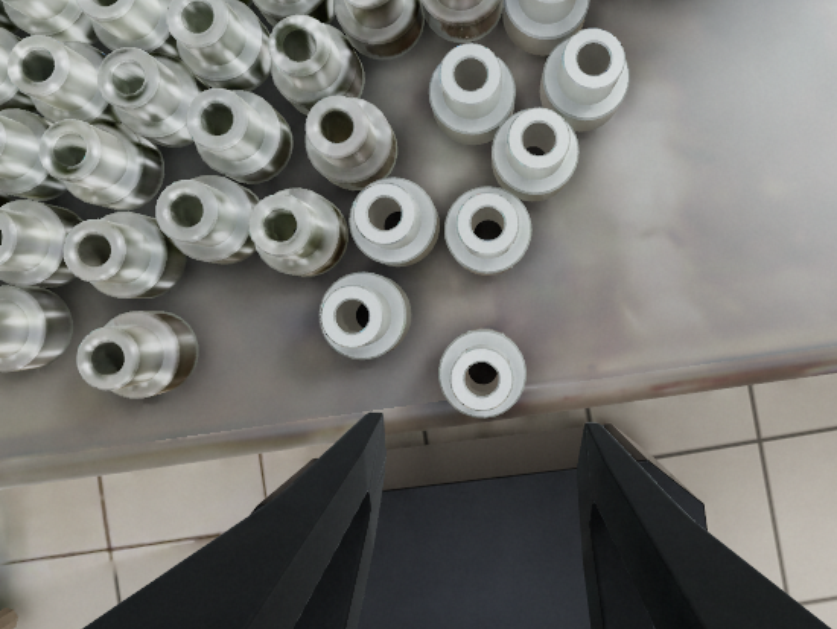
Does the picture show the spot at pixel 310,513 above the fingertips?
No.
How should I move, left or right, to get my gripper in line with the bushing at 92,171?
Easy: left.
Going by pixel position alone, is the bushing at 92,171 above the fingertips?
Yes.
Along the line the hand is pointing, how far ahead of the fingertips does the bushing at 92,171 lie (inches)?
3.4 in along the approach axis.
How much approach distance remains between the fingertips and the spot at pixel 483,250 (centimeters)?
Still 7.3 cm.
